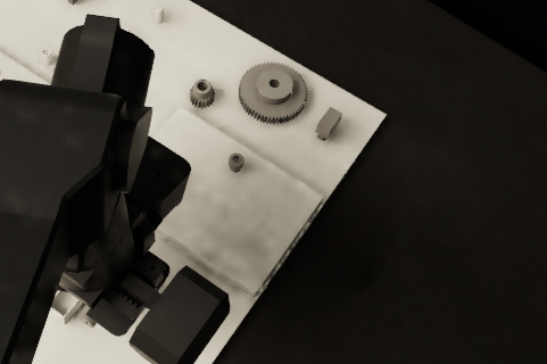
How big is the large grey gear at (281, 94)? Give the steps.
Real size ≈ 6.3 cm
Edge pixels: (239, 85), (307, 100)
Size in pixels = sqrt((307 - 239)^2 + (100 - 85)^2) = 70 px
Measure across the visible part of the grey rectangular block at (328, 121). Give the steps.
Real size ≈ 3.1 cm
Edge pixels: (317, 137), (337, 110)
Size in pixels = sqrt((337 - 317)^2 + (137 - 110)^2) = 34 px
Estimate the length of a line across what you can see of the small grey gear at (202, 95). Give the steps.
Real size ≈ 2.6 cm
Edge pixels: (202, 79), (202, 108)
Size in pixels = 108 - 79 = 29 px
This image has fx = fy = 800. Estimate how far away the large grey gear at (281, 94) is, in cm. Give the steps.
Depth = focal length * real size / size in pixels = 800 * 6.3 / 70 = 72.0 cm
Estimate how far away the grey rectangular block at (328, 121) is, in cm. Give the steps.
Depth = focal length * real size / size in pixels = 800 * 3.1 / 34 = 72.9 cm
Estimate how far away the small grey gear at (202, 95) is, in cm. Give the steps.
Depth = focal length * real size / size in pixels = 800 * 2.6 / 29 = 71.7 cm
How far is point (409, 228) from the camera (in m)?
0.677
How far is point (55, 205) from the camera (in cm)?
32.4
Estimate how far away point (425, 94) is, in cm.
74.6
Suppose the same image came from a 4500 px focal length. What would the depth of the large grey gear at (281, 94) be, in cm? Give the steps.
Depth = focal length * real size / size in pixels = 4500 * 6.3 / 70 = 405.0 cm
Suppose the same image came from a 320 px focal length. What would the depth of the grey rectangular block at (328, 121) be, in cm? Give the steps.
Depth = focal length * real size / size in pixels = 320 * 3.1 / 34 = 29.2 cm
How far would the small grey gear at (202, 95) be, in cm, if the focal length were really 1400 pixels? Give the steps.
Depth = focal length * real size / size in pixels = 1400 * 2.6 / 29 = 125.5 cm
